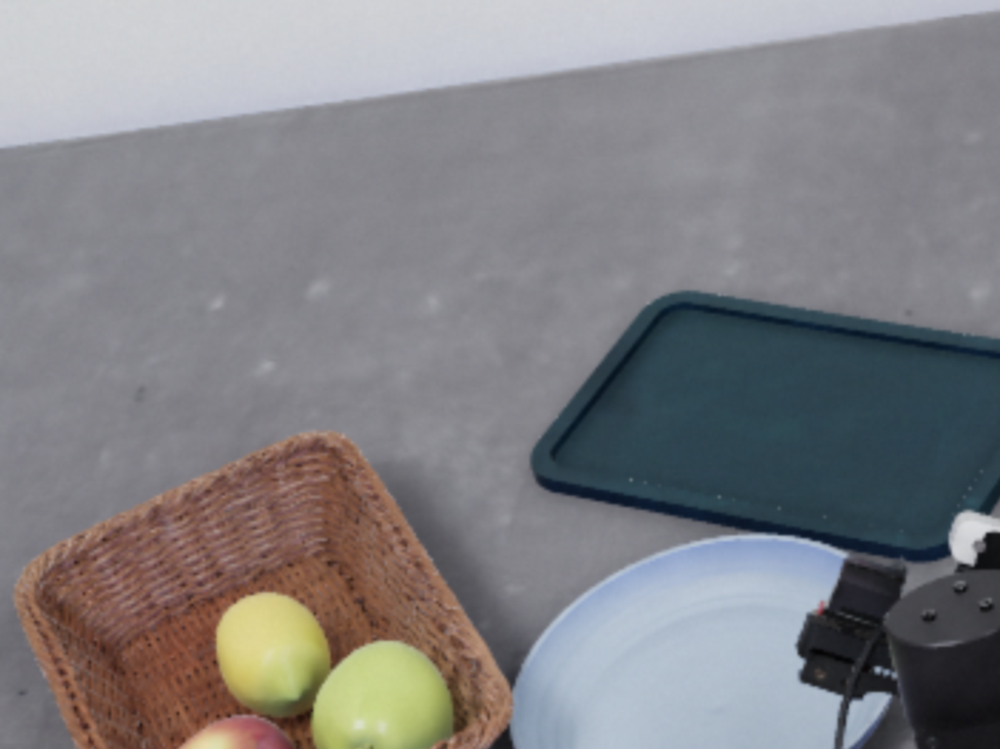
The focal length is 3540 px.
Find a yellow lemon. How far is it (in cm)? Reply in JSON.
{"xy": [286, 639], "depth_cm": 175.8}
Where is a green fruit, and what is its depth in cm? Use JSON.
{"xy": [403, 687], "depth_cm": 168.3}
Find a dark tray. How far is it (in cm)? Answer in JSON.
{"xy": [807, 388], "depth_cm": 190.5}
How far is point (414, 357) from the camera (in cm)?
202.4
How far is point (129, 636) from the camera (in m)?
1.876
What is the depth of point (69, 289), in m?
2.165
